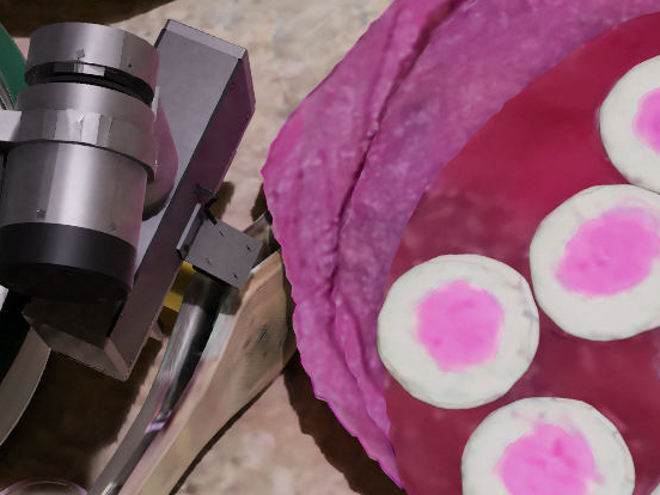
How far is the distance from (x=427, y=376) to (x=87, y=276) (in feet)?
0.917

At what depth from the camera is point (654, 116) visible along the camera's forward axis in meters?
0.848

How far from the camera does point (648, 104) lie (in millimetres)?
852

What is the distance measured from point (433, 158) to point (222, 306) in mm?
139

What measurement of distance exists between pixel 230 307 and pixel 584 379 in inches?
7.60

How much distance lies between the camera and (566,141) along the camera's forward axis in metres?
0.858

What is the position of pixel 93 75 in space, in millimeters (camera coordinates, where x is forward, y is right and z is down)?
(606, -88, -64)

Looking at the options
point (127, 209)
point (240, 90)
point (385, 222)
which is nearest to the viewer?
point (127, 209)

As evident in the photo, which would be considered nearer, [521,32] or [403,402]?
[403,402]

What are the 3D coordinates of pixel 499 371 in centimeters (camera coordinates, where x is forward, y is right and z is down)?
(81.8, 8.5, 6.2)

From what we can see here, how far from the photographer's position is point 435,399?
2.690ft

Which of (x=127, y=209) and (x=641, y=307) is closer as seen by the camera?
(x=127, y=209)

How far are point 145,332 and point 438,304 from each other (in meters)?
0.151

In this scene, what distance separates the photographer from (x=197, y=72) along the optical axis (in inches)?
30.48

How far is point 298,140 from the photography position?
0.901 meters

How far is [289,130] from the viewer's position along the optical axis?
2.967 ft

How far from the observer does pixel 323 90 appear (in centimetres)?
91.0
